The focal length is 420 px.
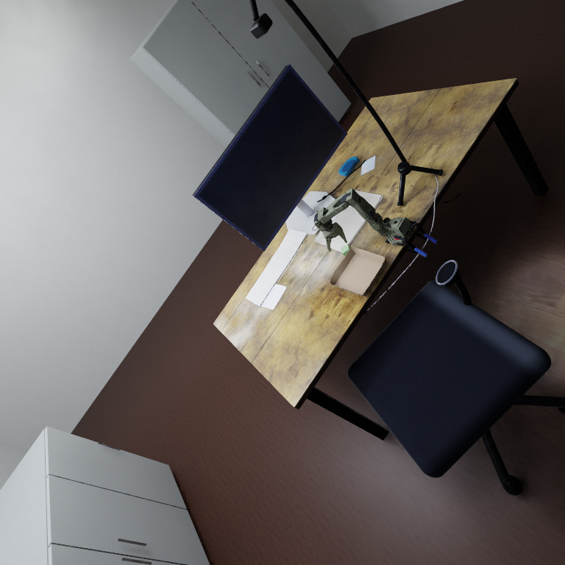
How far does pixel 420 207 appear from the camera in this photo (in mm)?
1509

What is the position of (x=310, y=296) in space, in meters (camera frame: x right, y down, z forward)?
(0.110, 0.057, 1.677)

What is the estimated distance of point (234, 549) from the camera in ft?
6.72

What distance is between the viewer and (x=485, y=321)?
127.0cm

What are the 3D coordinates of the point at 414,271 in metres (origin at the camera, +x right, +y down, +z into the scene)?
(0.685, -0.055, 2.175)

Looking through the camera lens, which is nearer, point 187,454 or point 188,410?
point 187,454

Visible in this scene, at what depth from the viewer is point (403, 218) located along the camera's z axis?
1.43m

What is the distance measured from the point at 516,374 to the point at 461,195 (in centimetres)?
134.2

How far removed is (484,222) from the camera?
6.673 ft

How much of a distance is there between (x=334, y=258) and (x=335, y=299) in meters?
0.20

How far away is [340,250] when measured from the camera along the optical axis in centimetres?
167.4

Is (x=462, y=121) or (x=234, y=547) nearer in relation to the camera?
(x=462, y=121)

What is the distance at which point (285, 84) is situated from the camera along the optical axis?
63.99 inches

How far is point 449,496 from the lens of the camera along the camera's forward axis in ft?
4.98

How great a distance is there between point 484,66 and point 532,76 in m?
0.41

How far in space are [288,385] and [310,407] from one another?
2.458ft

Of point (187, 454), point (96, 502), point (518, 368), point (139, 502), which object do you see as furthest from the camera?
point (187, 454)
